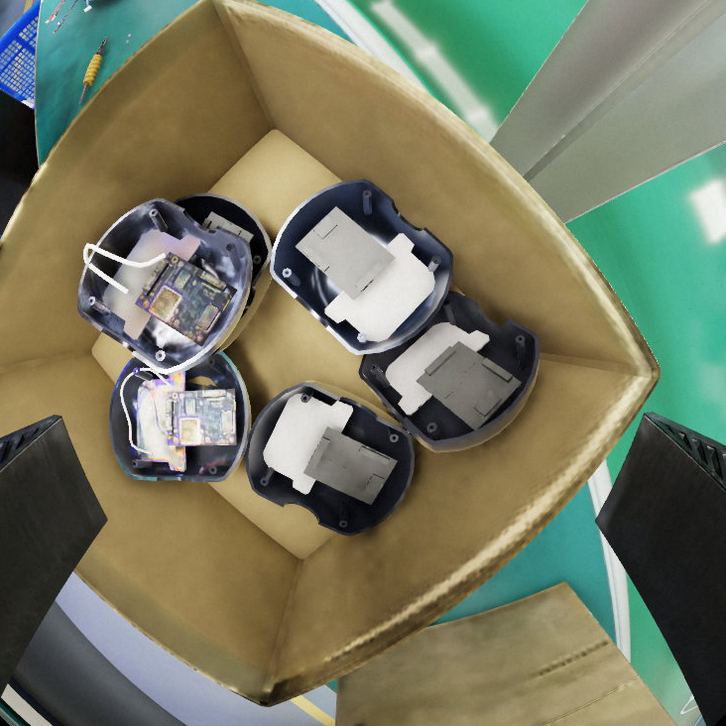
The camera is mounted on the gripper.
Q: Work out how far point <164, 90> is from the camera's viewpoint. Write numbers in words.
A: one hundred thirty millimetres
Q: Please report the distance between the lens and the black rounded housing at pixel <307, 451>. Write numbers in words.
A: two hundred forty-three millimetres
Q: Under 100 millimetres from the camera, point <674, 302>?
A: no
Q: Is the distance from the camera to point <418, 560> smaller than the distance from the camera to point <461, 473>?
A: yes
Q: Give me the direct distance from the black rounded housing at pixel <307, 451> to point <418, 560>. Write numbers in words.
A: one hundred thirteen millimetres
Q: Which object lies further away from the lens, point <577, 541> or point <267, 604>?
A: point <577, 541>
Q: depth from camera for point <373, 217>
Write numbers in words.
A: two hundred thirty-nine millimetres
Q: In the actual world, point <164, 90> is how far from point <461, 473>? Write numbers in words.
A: two hundred eighty-two millimetres
